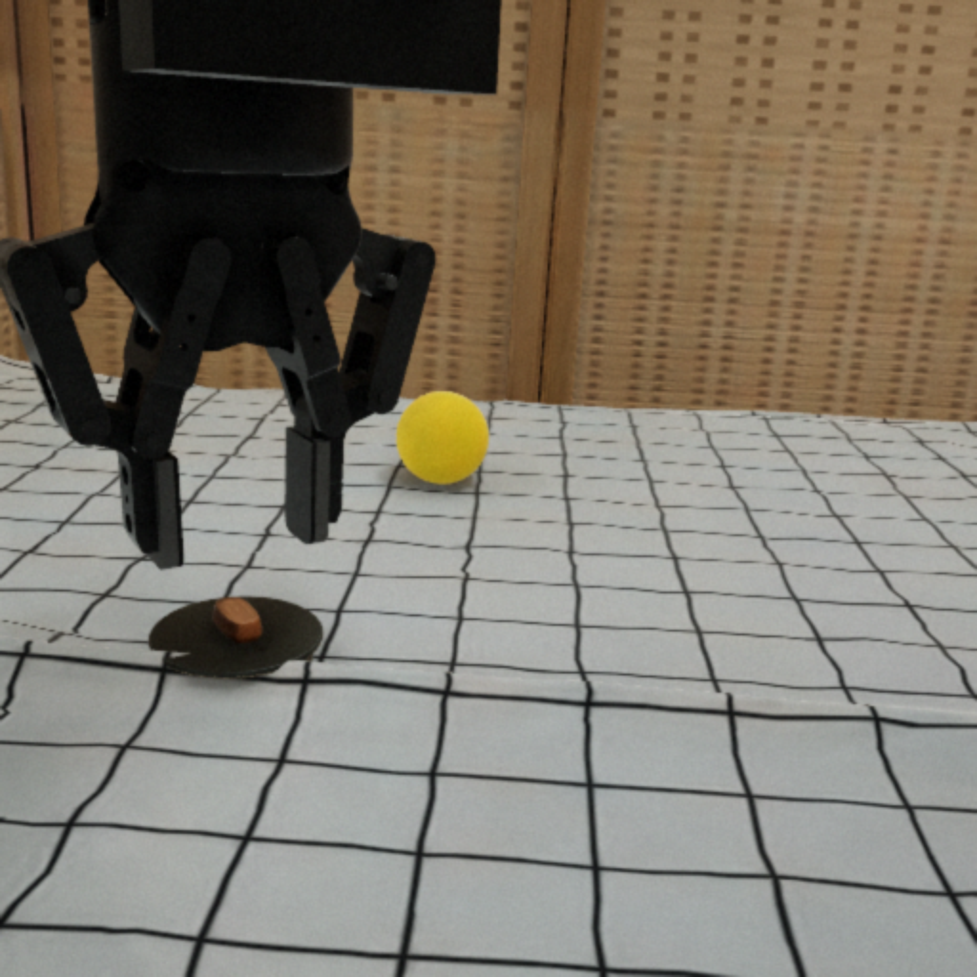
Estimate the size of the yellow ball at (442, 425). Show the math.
Real span: about 4.9 cm
Endpoints: (442, 391), (442, 484)
Apparent span = 484 - 391 = 93 px
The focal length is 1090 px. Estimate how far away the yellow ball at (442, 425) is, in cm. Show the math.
Depth = focal length * real span / apparent span = 1090 * 4.9 / 93 = 57.4 cm
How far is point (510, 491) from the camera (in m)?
0.582
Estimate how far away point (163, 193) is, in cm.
31.1
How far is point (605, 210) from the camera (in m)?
1.008
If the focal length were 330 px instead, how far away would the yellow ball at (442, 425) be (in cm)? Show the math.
Depth = focal length * real span / apparent span = 330 * 4.9 / 93 = 17.4 cm
